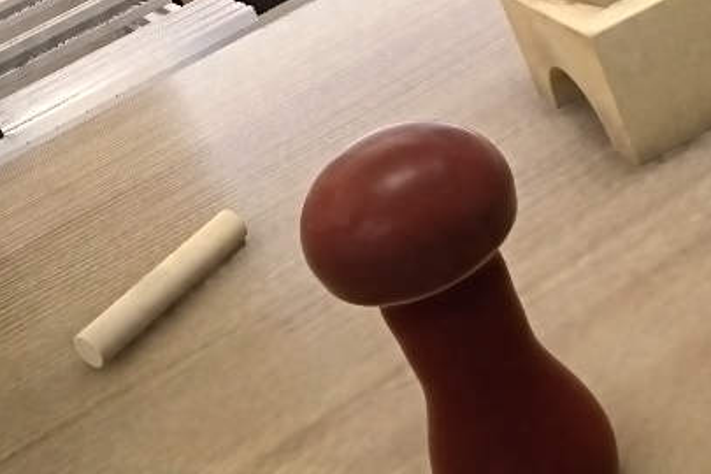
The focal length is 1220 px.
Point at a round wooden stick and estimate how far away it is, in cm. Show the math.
Pixel: (93, 339)
Endpoints: (81, 358), (239, 216)
Size in pixels = sqrt((239 - 81)^2 + (358 - 216)^2) = 212 px
Actual size ≈ 4.9 cm
Distance = focal length * actual size / size in pixels = 1220 * 4.9 / 212 = 28.2 cm
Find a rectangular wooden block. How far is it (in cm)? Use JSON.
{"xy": [669, 60], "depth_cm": 24.0}
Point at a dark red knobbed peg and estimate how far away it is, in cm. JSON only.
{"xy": [448, 299], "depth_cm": 14.7}
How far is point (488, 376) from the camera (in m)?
0.15
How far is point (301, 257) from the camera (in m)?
0.27
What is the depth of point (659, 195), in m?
0.23
